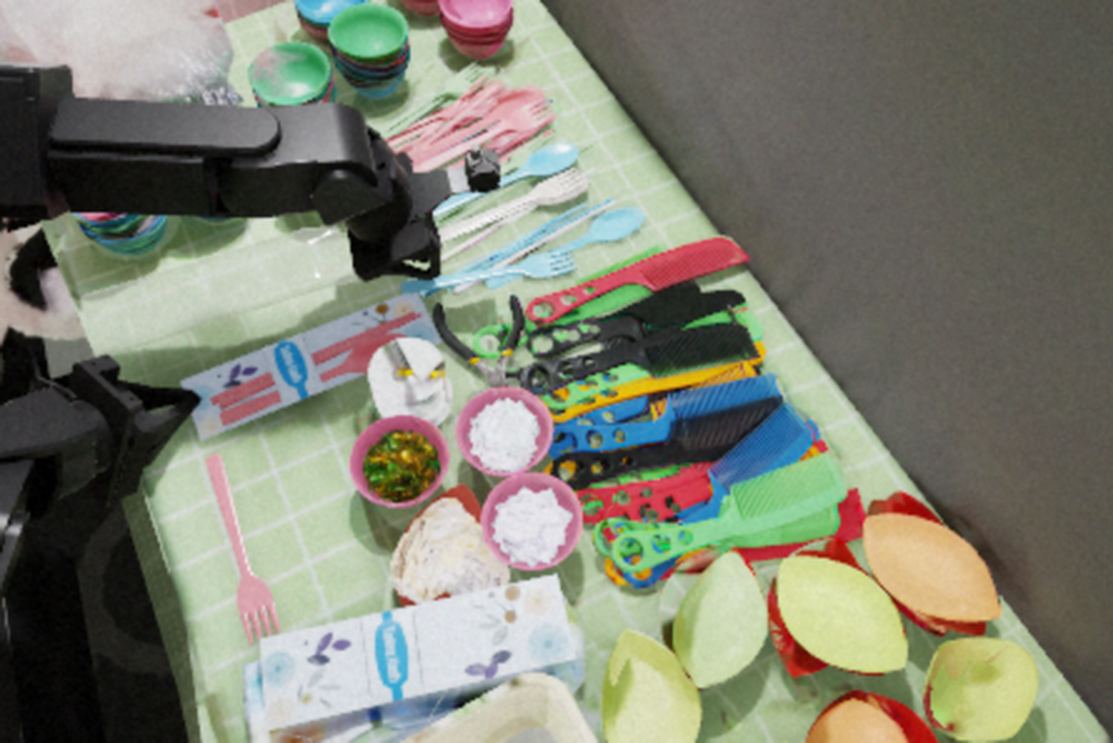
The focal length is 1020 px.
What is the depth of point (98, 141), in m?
0.69
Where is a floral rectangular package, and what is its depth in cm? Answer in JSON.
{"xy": [308, 691], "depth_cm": 70.1}
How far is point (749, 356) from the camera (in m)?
0.89
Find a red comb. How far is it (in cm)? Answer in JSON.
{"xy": [606, 494], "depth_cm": 82.1}
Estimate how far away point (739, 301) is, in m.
0.93
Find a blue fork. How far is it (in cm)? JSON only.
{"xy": [531, 266], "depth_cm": 94.1}
